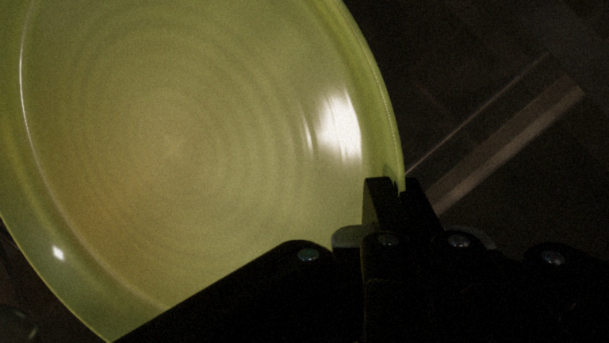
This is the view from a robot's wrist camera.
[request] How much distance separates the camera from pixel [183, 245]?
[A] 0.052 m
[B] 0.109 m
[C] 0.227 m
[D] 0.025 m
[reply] [C] 0.227 m
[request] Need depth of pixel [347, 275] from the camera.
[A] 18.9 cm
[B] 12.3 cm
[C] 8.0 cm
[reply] [B] 12.3 cm
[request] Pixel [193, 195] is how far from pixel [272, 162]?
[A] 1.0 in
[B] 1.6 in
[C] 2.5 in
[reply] [B] 1.6 in
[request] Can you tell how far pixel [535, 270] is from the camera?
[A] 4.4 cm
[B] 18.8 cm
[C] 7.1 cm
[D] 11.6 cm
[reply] [D] 11.6 cm
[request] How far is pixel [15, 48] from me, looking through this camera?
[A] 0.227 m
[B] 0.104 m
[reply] [A] 0.227 m
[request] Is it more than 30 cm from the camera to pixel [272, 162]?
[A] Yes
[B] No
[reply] [B] No
